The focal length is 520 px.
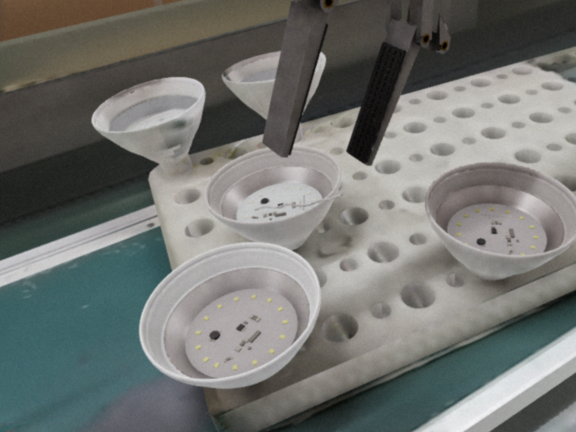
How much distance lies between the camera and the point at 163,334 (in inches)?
14.04

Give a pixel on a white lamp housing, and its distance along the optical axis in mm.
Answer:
(216, 196), 473 mm

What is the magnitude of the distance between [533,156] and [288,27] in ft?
1.269

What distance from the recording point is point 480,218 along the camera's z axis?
0.415 m

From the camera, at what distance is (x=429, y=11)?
29.9 cm

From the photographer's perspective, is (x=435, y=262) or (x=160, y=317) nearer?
(x=160, y=317)

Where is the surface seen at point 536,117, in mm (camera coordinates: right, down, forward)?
(310, -123, 622)

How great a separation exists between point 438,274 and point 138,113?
0.390 m

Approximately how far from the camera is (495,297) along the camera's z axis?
39.3cm

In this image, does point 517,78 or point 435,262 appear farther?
point 517,78

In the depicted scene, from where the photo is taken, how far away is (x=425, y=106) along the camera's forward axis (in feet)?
2.202

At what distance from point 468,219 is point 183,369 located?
0.249 meters

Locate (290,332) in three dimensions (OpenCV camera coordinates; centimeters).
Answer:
(0.2, 8.0, 35.1)

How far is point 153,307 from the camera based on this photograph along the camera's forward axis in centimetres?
36.1

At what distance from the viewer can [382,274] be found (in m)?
0.436

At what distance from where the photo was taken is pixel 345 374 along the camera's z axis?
1.238 ft

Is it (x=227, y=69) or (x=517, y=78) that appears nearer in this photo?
(x=227, y=69)

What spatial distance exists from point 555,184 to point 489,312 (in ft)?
0.386
